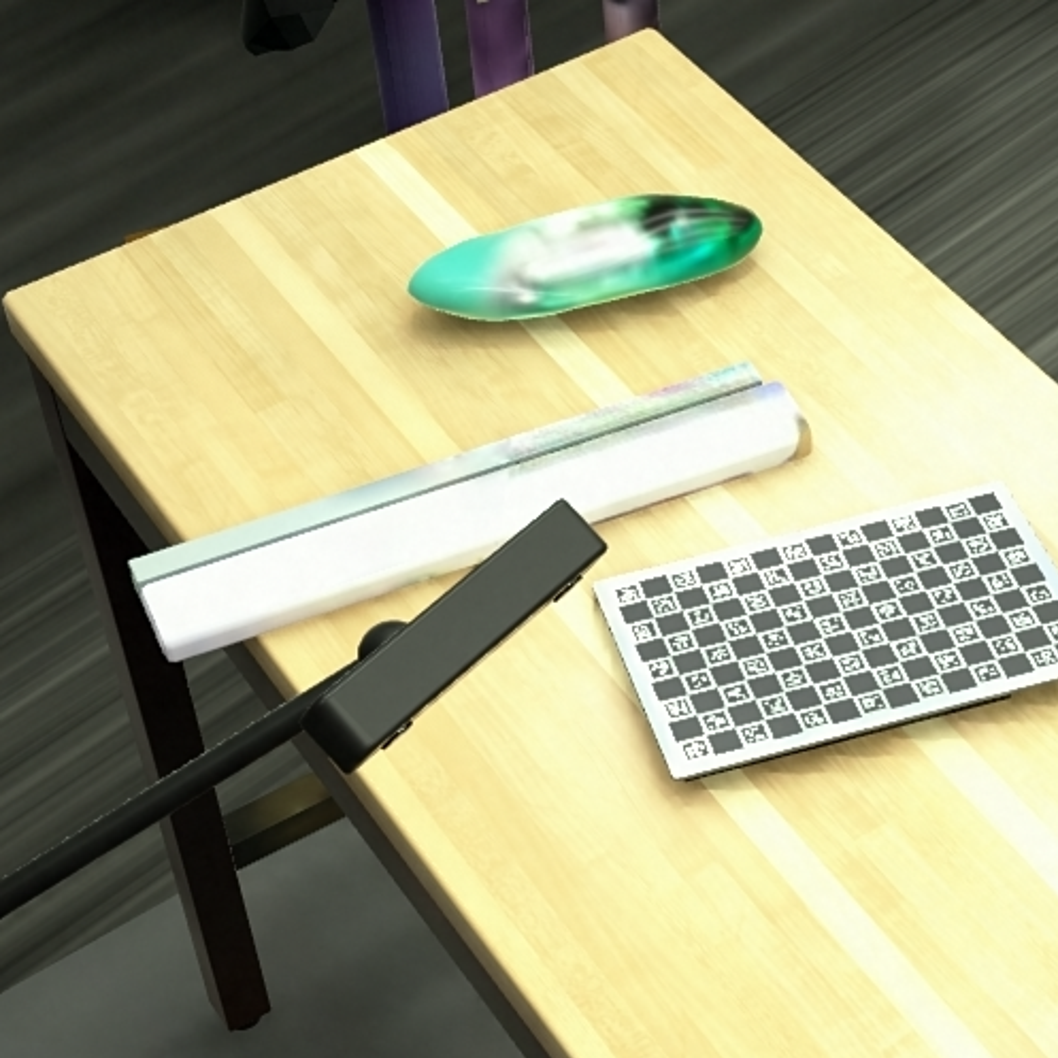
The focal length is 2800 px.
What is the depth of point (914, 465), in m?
2.000
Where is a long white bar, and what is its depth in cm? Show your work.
Position in the image: (224, 580)
Edges: (147, 613), (795, 403)
Apparent size = sqrt((795 - 147)**2 + (613 - 403)**2) = 681 px
Physical size ~ 48.2 cm
Depth = focal length * physical size / apparent size = 2800 * 48.2 / 681 = 198.2 cm
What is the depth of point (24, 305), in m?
2.158
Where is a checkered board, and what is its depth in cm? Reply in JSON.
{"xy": [795, 629], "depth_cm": 187.4}
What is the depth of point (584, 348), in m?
2.100
